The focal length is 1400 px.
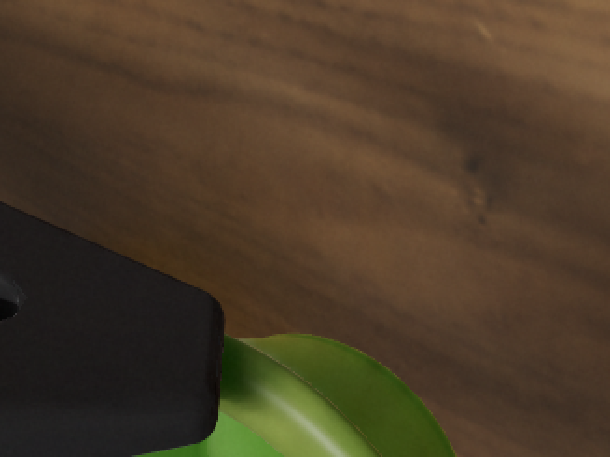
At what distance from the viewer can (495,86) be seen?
10.69 inches

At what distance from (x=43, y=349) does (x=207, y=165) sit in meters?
0.253

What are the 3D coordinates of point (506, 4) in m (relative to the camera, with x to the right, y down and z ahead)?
(0.038, -0.043, 0.264)

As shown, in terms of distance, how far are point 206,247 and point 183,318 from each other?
253mm

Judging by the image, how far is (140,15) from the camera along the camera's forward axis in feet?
1.174

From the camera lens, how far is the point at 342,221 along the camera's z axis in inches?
12.45

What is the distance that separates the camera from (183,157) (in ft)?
1.174

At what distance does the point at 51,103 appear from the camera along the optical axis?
1.317 feet

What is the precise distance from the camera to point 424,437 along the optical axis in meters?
0.125

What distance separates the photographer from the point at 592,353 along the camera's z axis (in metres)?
0.269

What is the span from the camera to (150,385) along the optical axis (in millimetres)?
99

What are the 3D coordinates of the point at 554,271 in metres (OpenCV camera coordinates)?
(0.049, 0.008, 0.271)

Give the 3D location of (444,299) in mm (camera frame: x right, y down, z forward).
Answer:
(30, 15, 297)

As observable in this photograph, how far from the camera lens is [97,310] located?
105 mm
